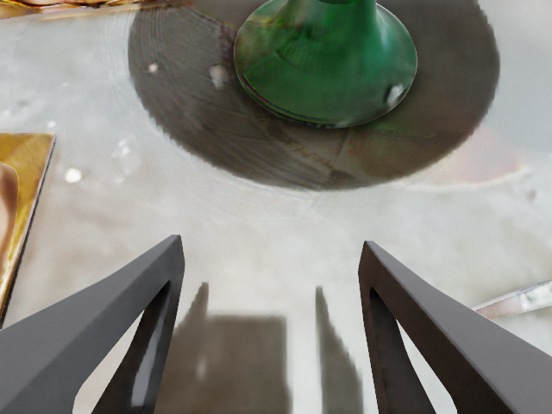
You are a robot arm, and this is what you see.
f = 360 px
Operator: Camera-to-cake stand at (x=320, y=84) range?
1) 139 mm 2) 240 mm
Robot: 2
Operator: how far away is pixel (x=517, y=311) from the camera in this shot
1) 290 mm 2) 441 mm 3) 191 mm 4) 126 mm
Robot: 3
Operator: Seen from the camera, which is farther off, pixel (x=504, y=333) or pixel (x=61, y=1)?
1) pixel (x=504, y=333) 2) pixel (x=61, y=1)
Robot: 2
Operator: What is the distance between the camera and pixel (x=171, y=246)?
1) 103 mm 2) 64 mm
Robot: 1
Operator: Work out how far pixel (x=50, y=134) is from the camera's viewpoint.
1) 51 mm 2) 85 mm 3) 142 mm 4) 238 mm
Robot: 4
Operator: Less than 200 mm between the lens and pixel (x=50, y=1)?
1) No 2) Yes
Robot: 1
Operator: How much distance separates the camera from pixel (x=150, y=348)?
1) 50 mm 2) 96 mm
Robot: 2
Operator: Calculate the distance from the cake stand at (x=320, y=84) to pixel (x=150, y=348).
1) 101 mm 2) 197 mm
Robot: 2
